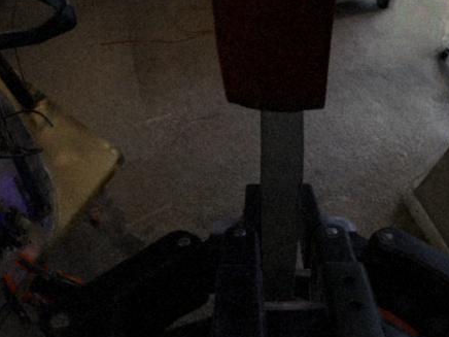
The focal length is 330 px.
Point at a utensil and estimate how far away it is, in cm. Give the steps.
Location: (262, 62)
Endpoints: (223, 85), (325, 96)
Size in the image = √((325 - 223)² + (96 - 85)²) = 103 px
Actual size ≈ 3.4 cm
Distance from the camera = focal length · actual size / size in the image = 330 · 3.4 / 103 = 10.9 cm
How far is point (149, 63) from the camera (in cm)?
175.5
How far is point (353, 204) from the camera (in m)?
1.241
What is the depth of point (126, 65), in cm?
175.5
